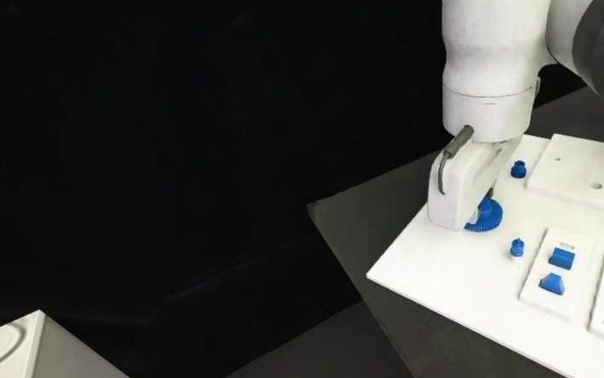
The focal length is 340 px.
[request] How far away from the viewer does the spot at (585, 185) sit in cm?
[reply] In this image, the depth of the spot at (585, 185) is roughly 36.6 cm.
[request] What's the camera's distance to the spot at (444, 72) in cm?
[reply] The estimated depth of the spot at (444, 72) from the camera is 30.1 cm.
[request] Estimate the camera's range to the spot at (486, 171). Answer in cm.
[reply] The spot at (486, 171) is at a depth of 31.2 cm.
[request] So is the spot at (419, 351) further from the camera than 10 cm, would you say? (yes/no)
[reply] Yes
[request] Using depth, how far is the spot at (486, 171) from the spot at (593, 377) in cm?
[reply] The estimated distance from the spot at (593, 377) to the spot at (486, 171) is 20.4 cm.
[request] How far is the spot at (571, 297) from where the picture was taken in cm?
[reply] The distance between the camera and the spot at (571, 297) comes out to 27.1 cm.
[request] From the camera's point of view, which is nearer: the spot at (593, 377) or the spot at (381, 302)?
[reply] The nearer to the camera, of the spot at (593, 377) and the spot at (381, 302), is the spot at (593, 377).
